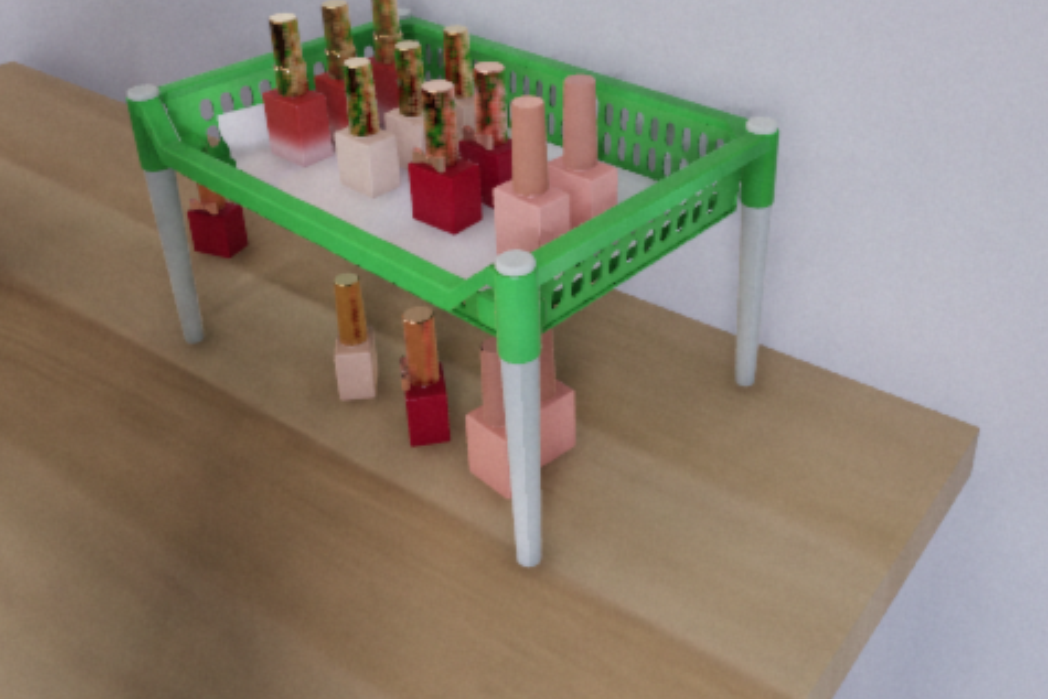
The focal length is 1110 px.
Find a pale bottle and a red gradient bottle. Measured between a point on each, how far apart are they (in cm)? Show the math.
Pale bottle: at (369, 168), depth ≈ 59.5 cm
Red gradient bottle: at (294, 122), depth ≈ 62.5 cm
Difference in the image plane ≈ 5.6 cm
Depth difference = 62.5 − 59.5 = 3.0 cm
Total distance = √(difference in the image plane² + depth difference²) = √(5.6² + 3.0²) = 6.4 cm
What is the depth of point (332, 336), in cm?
69.9
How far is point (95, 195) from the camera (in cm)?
86.8
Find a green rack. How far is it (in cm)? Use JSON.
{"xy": [519, 347], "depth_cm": 46.5}
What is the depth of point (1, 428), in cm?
61.7
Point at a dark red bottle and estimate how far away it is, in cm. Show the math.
Position in the image: (460, 190)
Edge pixels: (410, 200), (480, 194)
Span in the image = √((480 − 410)² + (200 − 194)²) = 70 px
True span ≈ 3.7 cm
Distance = focal length × true span ÷ span in the image = 1110 × 3.7 ÷ 70 = 58.7 cm
